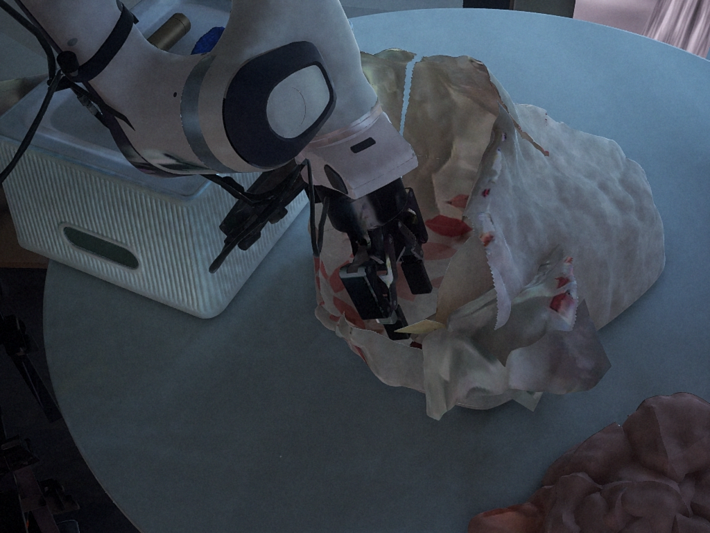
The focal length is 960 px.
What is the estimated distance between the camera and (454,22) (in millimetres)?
1429

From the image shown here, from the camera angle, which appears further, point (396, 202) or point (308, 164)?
point (396, 202)

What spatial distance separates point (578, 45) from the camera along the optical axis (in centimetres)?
138.4

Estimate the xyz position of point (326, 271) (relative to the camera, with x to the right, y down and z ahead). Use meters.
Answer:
(-0.032, 0.005, 1.057)

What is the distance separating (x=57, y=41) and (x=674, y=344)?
675 mm

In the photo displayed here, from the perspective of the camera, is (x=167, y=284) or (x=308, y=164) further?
(x=167, y=284)

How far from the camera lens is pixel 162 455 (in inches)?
36.20

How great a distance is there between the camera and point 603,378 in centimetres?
97.5

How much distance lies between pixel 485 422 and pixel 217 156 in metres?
0.394

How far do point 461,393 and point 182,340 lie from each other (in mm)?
331

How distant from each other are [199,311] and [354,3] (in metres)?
1.416

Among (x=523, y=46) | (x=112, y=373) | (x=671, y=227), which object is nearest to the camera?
(x=112, y=373)

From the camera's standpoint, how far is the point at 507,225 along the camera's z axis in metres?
0.848

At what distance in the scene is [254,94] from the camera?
69.8cm

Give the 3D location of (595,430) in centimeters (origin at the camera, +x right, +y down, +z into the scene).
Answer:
(23.5, 16.0, 93.3)

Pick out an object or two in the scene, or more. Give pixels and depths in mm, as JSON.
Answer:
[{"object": "bronze torch", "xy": [175, 34], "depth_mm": 1106}]

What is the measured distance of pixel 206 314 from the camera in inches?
40.63

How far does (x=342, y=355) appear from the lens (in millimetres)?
1000
